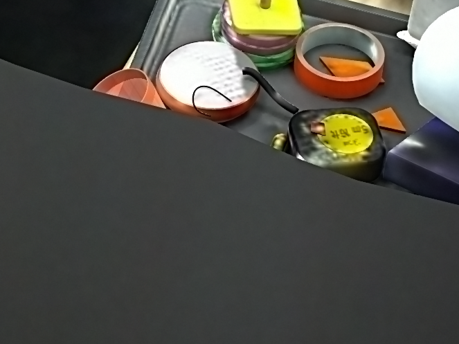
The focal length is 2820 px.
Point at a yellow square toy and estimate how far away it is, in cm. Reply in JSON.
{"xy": [262, 5], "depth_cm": 285.8}
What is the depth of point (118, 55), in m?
3.956
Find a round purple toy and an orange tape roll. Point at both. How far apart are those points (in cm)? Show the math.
Round purple toy: pixel (244, 42), depth ≈ 284.9 cm
Orange tape roll: pixel (338, 30), depth ≈ 290.0 cm
Gap in the image plane ≈ 10.0 cm
Depth gap = 290.0 − 284.9 = 5.1 cm
Total distance = √(gap in the image plane² + depth gap²) = √(10.0² + 5.1²) = 11.2 cm
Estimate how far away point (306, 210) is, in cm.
121.4
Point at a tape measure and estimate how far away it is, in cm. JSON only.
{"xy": [338, 129], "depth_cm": 276.5}
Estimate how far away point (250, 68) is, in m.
2.811
